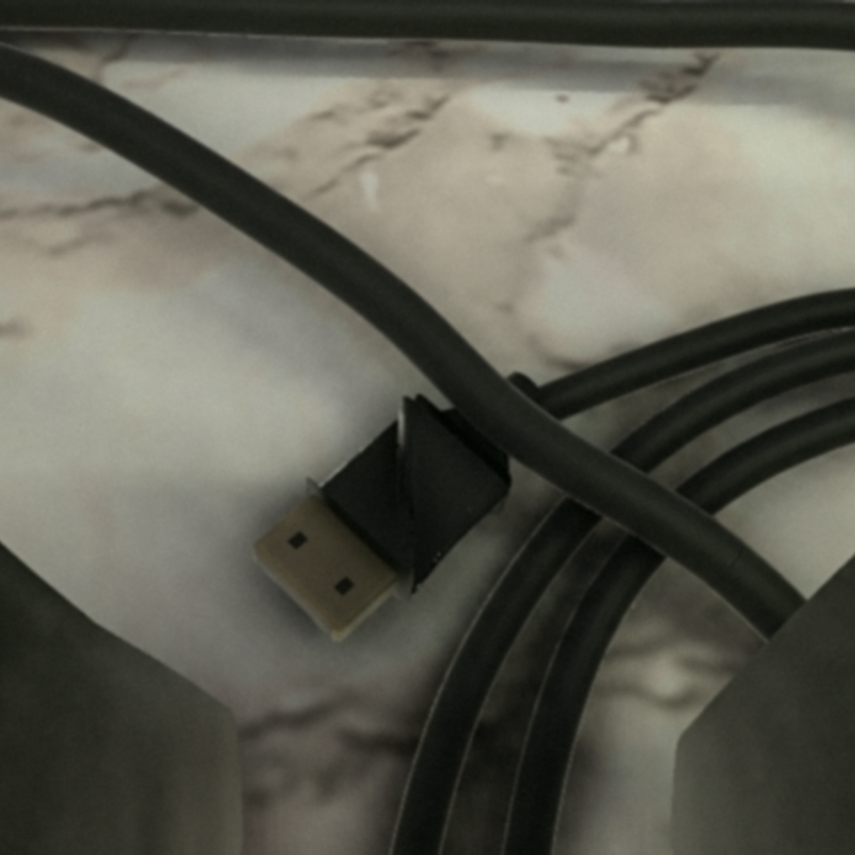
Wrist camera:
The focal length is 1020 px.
how much further forward from the gripper tips to the spot at (173,510)
Use meters. Digits only.
0.03
How far ahead, along the approach direction, is the spot at (73,485) from the gripper fingers, in meters? Digits only.
0.03
What is the two-direction offset between the gripper axis and the spot at (173,510), in meters?
left: 0.04 and up: 0.01
The spot at (73,485) is on the left or the right of the end effector?
left
